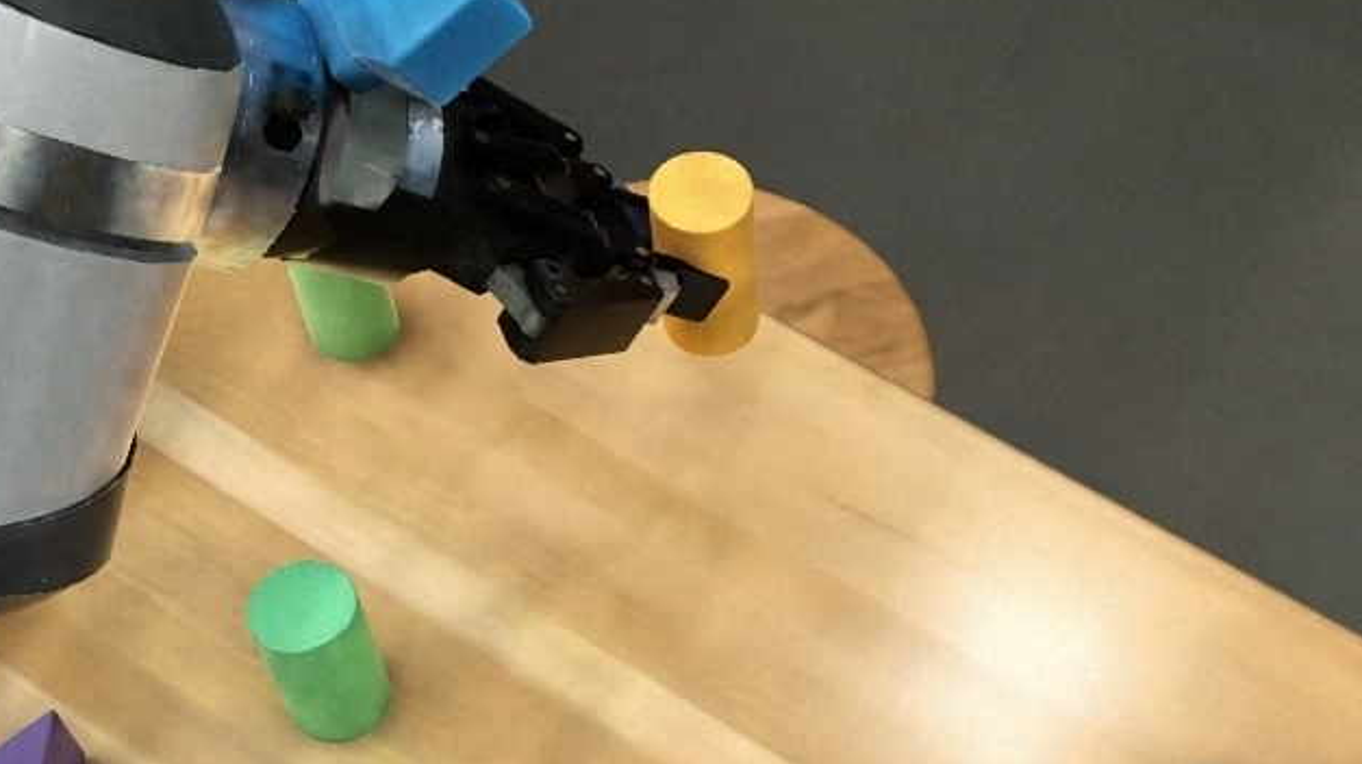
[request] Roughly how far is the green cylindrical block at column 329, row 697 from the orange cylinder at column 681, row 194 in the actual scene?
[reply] 224mm.
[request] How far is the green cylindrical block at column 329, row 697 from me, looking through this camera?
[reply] 733mm.
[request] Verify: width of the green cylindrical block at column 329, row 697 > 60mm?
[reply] Nope.
